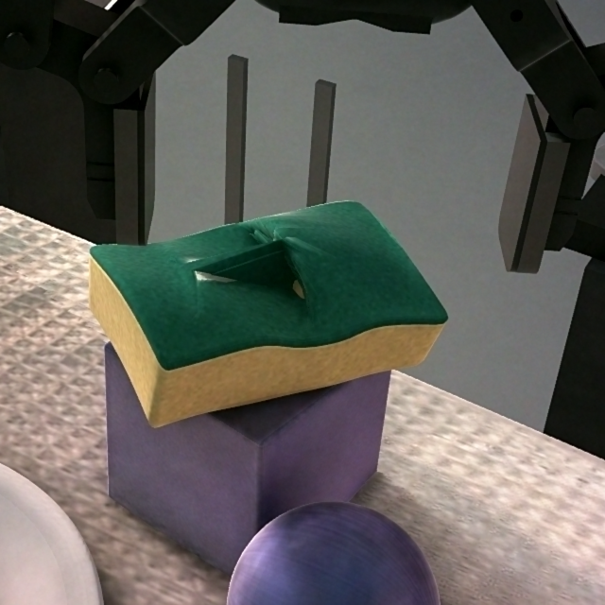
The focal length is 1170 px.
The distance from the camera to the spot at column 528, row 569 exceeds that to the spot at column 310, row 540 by 0.07 m.
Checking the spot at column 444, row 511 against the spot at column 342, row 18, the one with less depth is the spot at column 342, row 18.
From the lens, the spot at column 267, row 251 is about 0.36 m away.
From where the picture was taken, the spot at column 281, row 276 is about 0.37 m away.
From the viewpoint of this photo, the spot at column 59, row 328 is 0.49 m away.
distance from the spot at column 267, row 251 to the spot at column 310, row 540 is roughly 0.09 m
